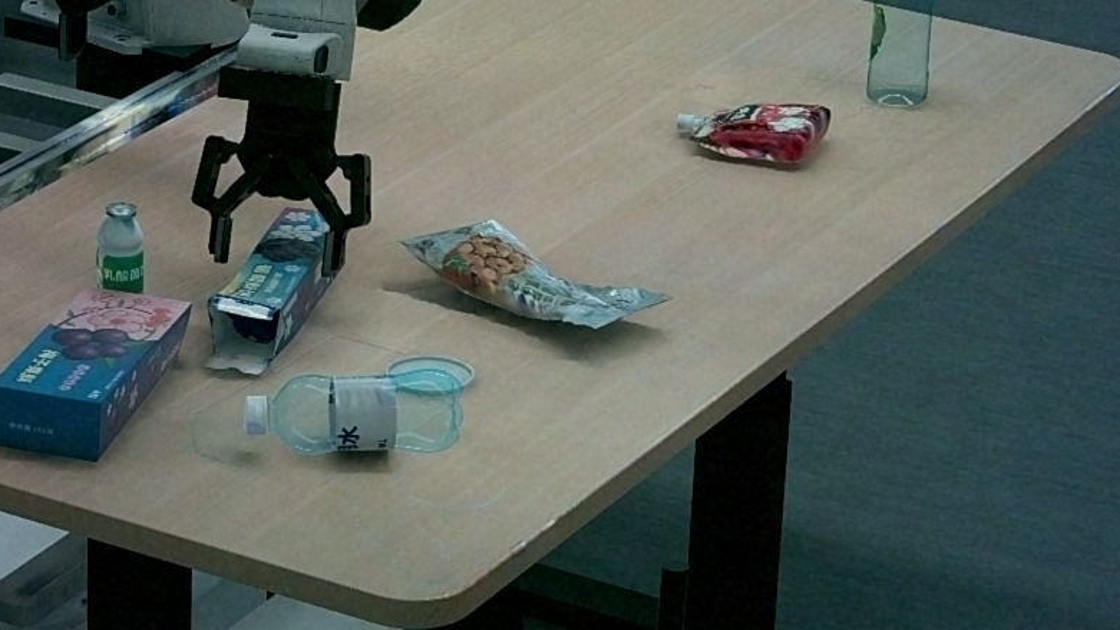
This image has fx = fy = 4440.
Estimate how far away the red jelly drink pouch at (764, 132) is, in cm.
417.1
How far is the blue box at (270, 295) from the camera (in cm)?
373.6
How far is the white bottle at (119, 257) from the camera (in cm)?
359.2
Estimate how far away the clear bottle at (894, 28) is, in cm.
421.0
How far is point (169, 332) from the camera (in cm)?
354.0
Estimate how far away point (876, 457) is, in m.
5.150
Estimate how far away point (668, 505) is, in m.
5.004
